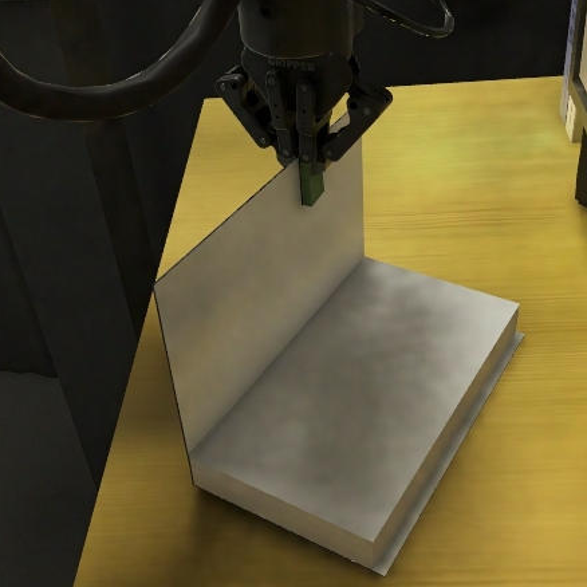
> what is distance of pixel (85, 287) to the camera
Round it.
Roughly 119cm.
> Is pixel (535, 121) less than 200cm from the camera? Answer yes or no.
yes
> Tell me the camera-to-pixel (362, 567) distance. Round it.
59cm from the camera.
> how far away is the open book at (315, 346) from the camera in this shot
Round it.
Close to 70cm.
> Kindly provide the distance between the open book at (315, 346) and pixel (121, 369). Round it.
64cm or so.
